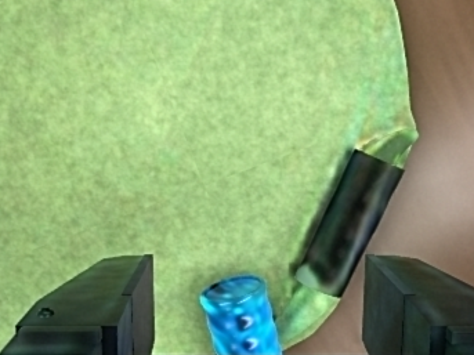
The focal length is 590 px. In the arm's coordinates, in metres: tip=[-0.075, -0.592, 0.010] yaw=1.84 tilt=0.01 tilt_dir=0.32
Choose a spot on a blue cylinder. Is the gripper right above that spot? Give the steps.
Blue cylinder: at (250, 310)
Where the gripper would land: (249, 229)
Gap right in the picture: about 0.000 m
Gap up in the picture: about -0.021 m
Picture right, in the arm's axes = (cos(yaw), sin(yaw)) = (cos(1.84), sin(1.84)) = (-0.266, 0.964)
Picture up, in the arm's axes = (-sin(yaw), cos(yaw)) = (-0.964, -0.266)
Move = gap right * picture right + gap up * picture up = 0.000 * (-0.266, 0.964) + (-0.021) * (-0.964, -0.266) = (0.020, 0.006) m
Target = tip + move = (-0.075, -0.592) + (0.020, 0.006) = (-0.055, -0.586) m
Distance to move = sqrt(0.020^2 + 0.006^2) = 0.021 m
Lined up (within 0.02 m)? 0.021 >= 0.02, so no
